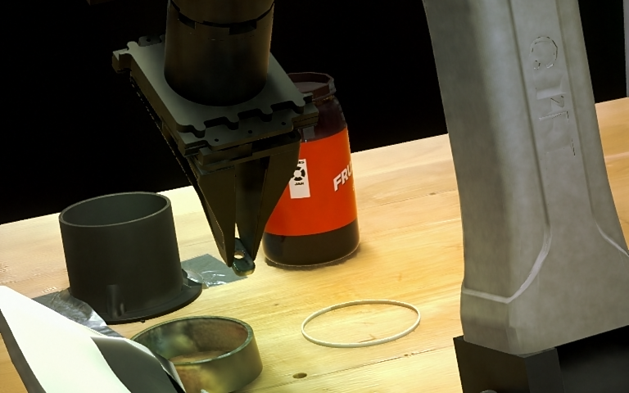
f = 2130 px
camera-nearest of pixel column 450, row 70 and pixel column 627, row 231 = pixel column 450, row 70
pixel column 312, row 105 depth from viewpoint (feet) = 4
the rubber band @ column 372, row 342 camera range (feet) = 4
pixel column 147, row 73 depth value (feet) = 4
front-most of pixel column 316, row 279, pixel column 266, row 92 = pixel column 266, row 92
